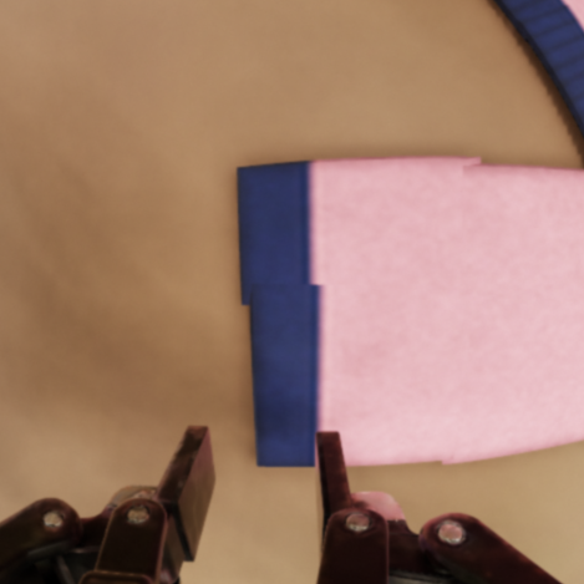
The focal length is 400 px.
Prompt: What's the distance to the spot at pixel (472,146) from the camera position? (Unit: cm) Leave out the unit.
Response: 13

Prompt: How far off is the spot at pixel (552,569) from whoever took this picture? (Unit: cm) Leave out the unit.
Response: 16

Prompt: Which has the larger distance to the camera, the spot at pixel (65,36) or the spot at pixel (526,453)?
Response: spot at pixel (526,453)

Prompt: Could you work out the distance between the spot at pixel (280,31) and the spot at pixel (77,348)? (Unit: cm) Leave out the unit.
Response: 14

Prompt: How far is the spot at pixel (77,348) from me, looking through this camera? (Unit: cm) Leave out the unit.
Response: 14

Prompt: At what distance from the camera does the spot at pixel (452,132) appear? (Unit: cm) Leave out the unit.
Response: 12

